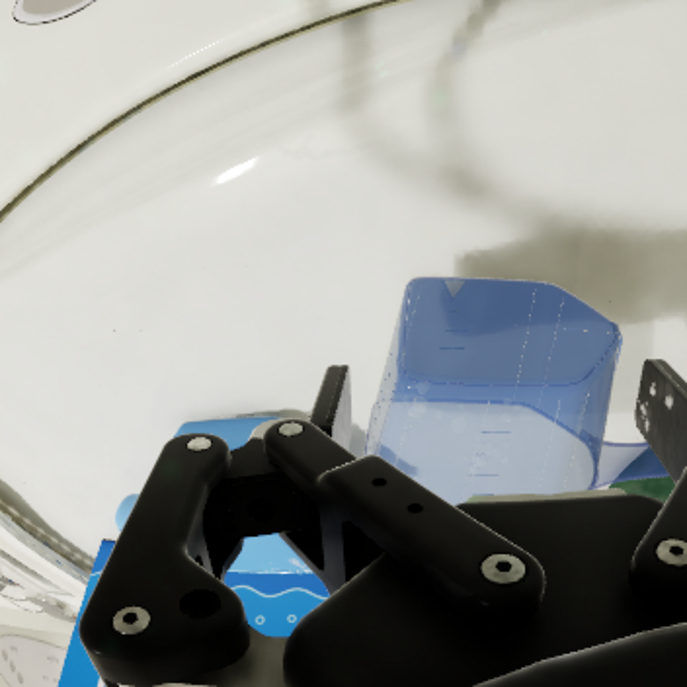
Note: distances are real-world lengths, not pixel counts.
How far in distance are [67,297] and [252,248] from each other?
90 millimetres

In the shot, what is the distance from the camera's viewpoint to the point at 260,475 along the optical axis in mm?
112

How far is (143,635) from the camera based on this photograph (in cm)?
6.6

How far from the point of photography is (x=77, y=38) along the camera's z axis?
0.17 metres

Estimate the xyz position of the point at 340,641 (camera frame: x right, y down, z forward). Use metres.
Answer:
(-0.001, 0.039, 0.068)

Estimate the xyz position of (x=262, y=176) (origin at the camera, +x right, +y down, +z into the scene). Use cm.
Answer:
(-2.6, -5.1, 17.0)

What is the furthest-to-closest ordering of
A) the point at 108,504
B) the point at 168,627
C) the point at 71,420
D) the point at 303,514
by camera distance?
the point at 108,504 → the point at 71,420 → the point at 303,514 → the point at 168,627

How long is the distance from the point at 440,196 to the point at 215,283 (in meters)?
0.09

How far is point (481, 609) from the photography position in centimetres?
6.7

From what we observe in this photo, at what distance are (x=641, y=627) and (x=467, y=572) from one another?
2.6 cm

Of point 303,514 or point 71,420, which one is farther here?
point 71,420

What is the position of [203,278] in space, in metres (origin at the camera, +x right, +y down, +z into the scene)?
(-0.050, -0.023, 0.198)

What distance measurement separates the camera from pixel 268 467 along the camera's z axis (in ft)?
0.38

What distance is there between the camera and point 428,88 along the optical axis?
145 millimetres

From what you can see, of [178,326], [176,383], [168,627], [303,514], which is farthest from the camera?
[176,383]

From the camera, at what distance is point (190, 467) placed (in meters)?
0.10

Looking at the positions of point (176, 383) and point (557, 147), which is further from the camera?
point (176, 383)

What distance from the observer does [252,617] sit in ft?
1.08

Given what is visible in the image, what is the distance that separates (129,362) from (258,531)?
0.481 ft

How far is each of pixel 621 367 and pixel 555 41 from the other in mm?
134

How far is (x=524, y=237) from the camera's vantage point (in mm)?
171

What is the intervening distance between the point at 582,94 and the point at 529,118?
0.02 meters

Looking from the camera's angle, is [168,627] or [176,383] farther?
[176,383]
